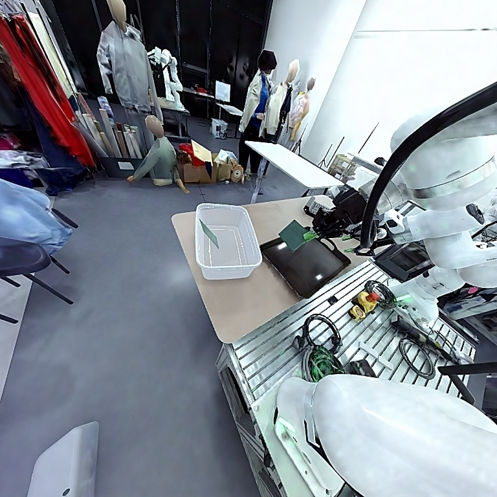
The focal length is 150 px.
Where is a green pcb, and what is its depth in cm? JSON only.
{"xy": [296, 231], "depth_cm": 52.6}
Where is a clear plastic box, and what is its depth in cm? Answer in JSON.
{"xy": [241, 235], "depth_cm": 71.3}
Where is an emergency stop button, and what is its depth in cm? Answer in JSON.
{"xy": [361, 299], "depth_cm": 72.3}
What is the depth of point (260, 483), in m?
0.720
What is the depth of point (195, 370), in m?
1.045
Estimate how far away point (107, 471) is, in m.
0.735
